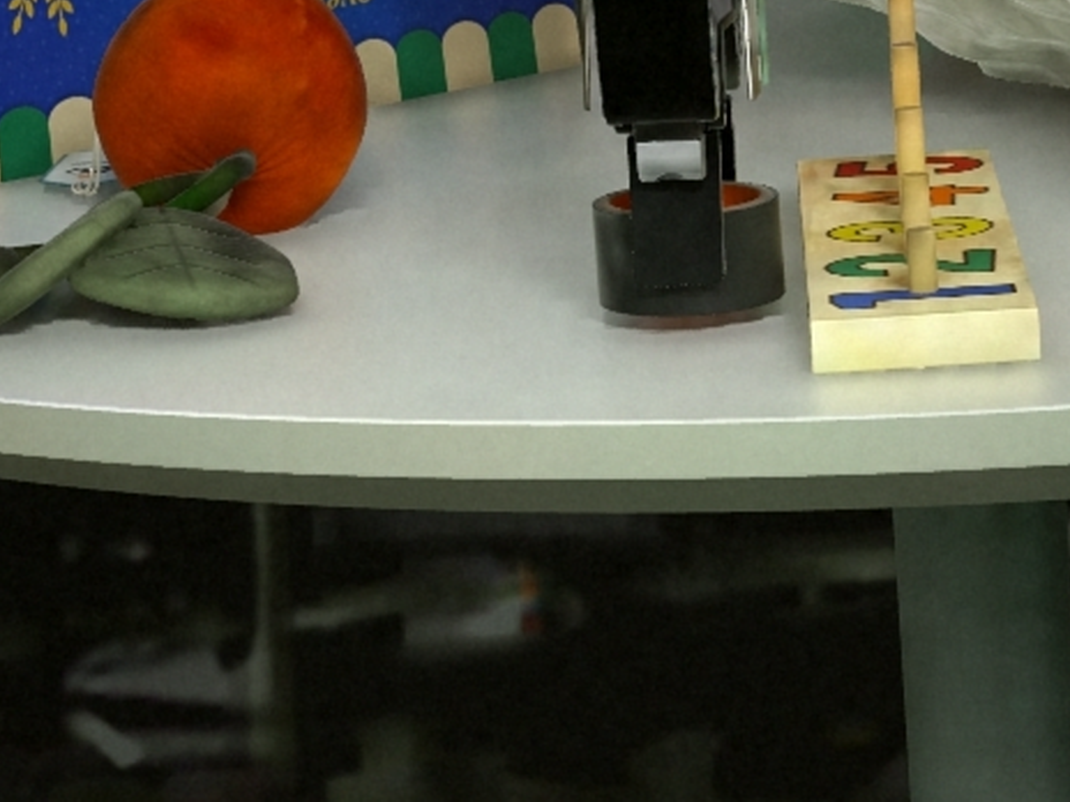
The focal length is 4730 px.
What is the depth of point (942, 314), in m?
1.093
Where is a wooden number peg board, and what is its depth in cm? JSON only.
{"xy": [875, 224], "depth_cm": 120.6}
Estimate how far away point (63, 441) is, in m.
1.125
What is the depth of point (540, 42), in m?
1.578
